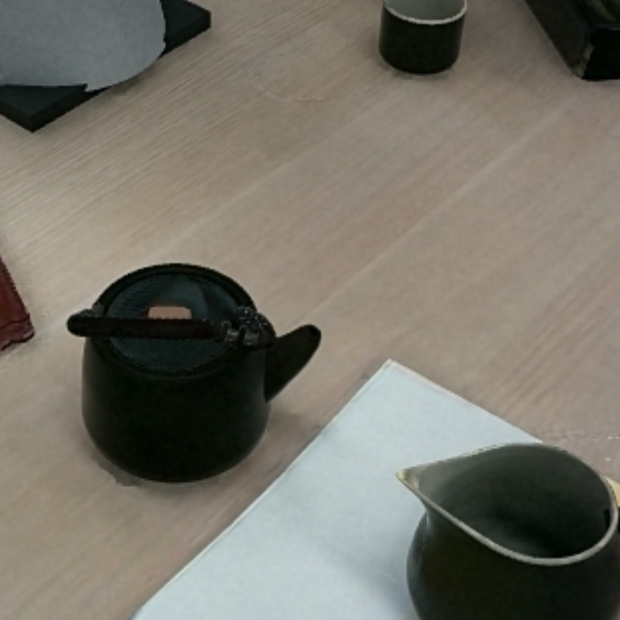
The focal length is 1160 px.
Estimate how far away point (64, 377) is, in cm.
59.4
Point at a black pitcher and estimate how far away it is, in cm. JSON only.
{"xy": [475, 549], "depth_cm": 44.5}
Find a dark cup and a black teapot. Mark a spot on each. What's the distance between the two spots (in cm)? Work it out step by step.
Dark cup: at (439, 8), depth ≈ 80.9 cm
Black teapot: at (212, 415), depth ≈ 51.7 cm
Gap across the image ≈ 30.2 cm
Depth gap = 80.9 - 51.7 = 29.2 cm
Straight-line distance = √(gap across the image² + depth gap²) = √(30.2² + 29.2²) = 42.0 cm
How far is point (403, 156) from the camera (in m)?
0.73
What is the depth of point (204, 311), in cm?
53.5
